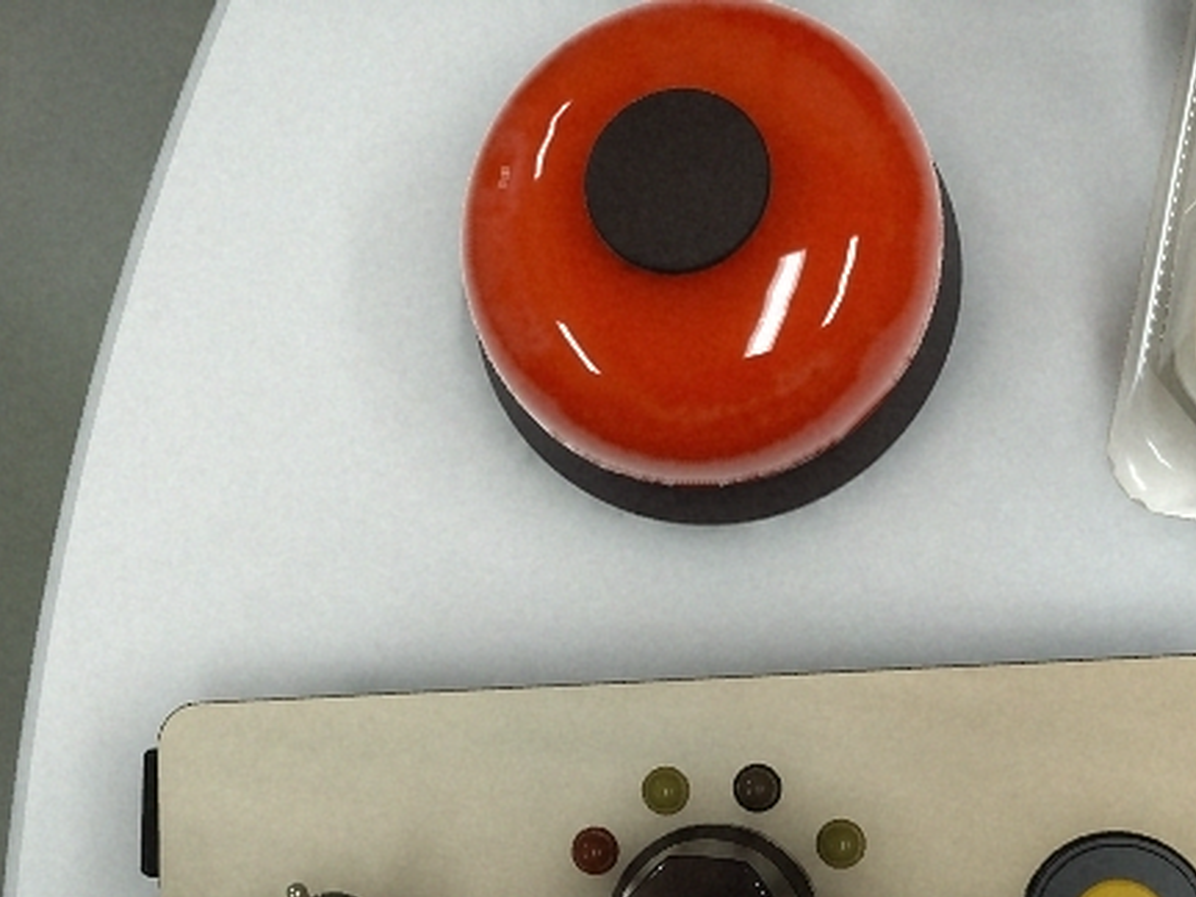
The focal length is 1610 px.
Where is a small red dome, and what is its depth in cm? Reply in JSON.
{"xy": [635, 222], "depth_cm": 19.6}
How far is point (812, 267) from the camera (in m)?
0.20
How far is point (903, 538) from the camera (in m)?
0.23
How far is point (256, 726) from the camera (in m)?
0.22
